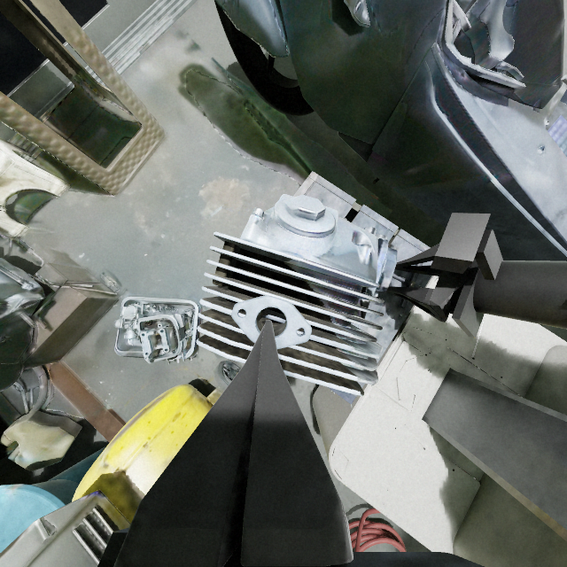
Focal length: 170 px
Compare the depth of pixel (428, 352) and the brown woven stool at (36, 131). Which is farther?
the brown woven stool at (36, 131)
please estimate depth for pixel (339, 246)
136 mm
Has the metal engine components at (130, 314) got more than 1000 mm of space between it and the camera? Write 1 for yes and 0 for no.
0
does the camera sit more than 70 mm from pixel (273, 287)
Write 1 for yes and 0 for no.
1
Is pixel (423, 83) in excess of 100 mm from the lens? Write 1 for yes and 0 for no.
1
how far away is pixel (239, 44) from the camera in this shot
559 mm
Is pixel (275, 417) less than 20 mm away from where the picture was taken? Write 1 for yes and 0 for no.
0
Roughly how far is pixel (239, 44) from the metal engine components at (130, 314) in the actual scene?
964 mm
